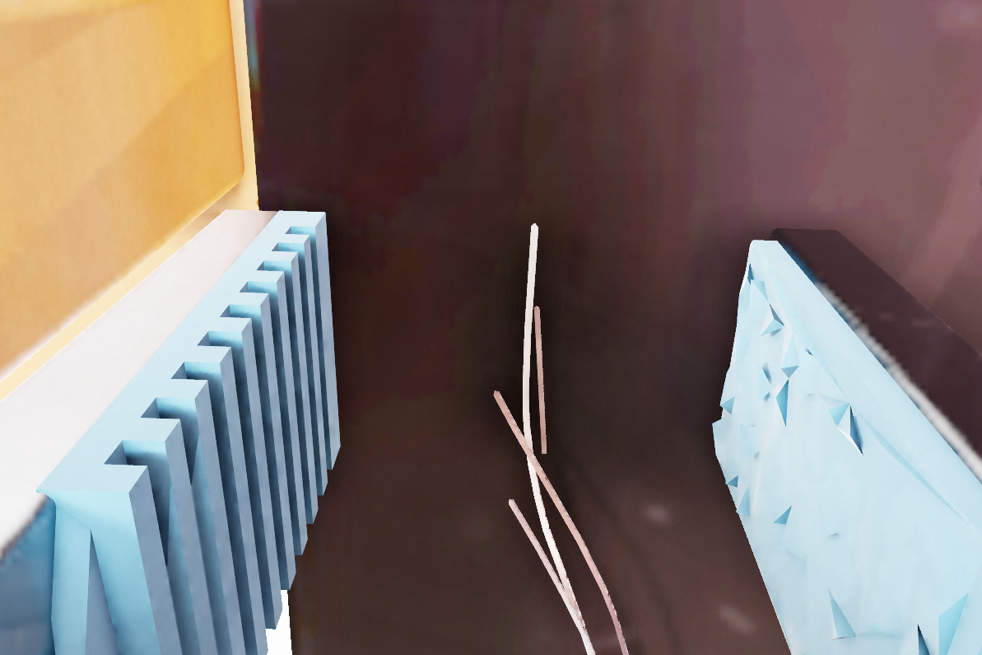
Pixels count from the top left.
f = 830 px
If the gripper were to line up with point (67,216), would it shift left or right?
left
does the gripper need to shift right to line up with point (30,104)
no
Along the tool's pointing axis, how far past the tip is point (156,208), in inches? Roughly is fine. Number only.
13
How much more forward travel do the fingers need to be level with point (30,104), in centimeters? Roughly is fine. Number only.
24
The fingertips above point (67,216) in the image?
no
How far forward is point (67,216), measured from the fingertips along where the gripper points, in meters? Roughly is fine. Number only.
0.25
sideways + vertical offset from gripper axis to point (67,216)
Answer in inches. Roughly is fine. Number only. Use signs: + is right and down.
[-7, 3]
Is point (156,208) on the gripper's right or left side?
left
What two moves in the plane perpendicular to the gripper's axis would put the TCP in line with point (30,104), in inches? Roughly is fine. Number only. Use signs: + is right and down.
[-7, 1]
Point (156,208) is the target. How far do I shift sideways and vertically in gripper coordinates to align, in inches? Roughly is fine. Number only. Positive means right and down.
[-7, 4]
